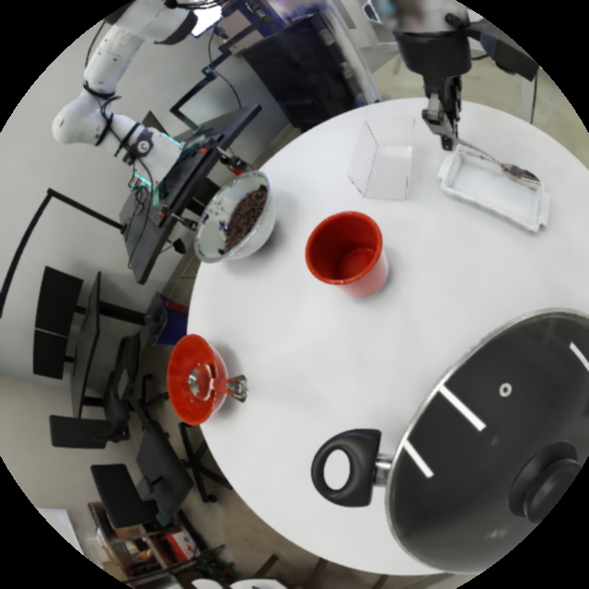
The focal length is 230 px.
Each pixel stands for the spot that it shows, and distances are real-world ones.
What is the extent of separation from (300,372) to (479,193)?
375 mm

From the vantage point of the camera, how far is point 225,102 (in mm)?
1275

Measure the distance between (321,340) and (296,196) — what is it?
11.00 inches

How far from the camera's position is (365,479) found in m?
0.140

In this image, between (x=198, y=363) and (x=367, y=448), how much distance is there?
0.373m

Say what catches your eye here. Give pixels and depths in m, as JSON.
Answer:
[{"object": "red cup", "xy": [338, 248], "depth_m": 0.312}, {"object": "clear box", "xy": [384, 150], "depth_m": 0.349}, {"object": "small spoon", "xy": [531, 182], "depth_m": 0.162}, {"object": "black pot", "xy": [374, 472], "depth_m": 0.146}, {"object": "silver bowl", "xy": [209, 236], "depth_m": 0.453}]

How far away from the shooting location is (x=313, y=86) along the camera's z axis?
1.014m

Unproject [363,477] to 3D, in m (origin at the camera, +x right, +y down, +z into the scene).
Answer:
(0.056, 0.148, 0.141)

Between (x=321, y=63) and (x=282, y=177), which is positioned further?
(x=321, y=63)

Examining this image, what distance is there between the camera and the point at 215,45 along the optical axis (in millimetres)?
891

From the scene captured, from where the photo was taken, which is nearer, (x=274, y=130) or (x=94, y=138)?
(x=94, y=138)

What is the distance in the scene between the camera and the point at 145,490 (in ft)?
2.115

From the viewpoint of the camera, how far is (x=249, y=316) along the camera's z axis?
1.304 ft

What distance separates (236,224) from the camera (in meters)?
0.463

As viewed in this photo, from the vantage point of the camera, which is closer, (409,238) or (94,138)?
(409,238)

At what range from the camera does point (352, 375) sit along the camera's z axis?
0.913 feet

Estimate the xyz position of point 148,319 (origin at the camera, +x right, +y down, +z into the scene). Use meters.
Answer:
(-1.025, 0.178, 1.398)

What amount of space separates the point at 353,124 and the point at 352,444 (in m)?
0.569
